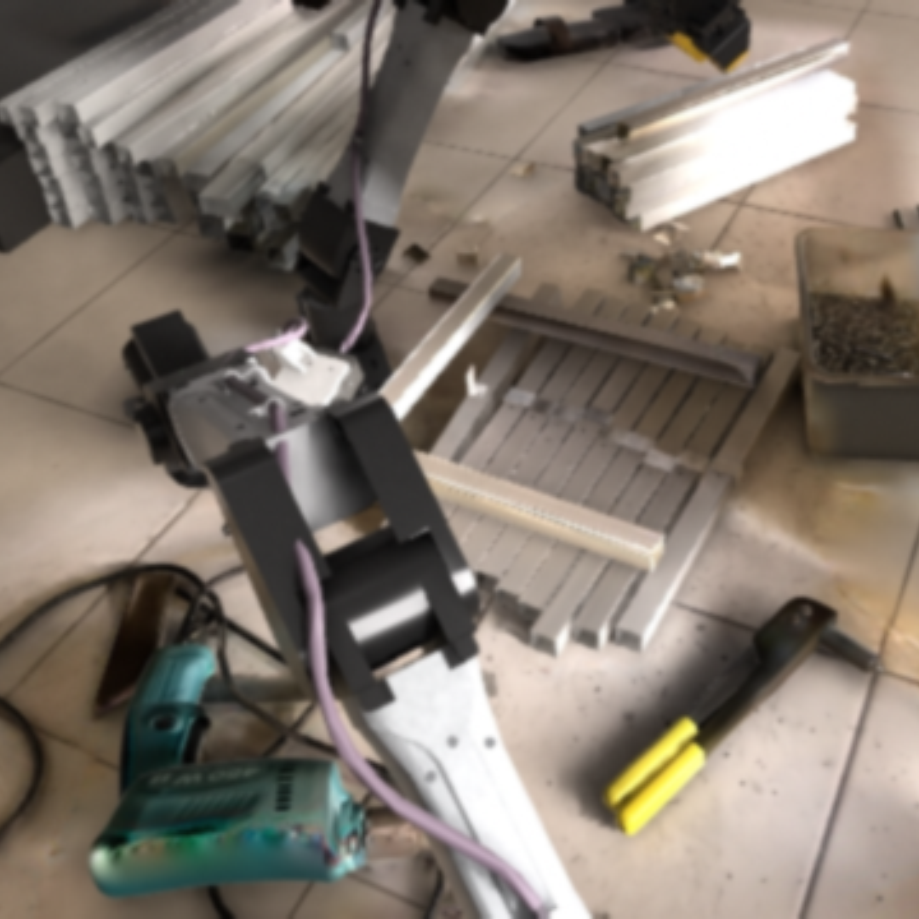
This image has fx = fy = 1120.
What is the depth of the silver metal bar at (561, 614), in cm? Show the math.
Actual span ≈ 9.5 cm
Opposite edges: (538, 650), (602, 555)
Span in the image = √((602 - 538)² + (650 - 555)²) = 115 px
Depth = focal length · actual span / span in the image = 1120 · 9.5 / 115 = 92.5 cm
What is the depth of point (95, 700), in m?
0.845
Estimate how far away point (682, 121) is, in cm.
129.4
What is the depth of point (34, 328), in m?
1.214
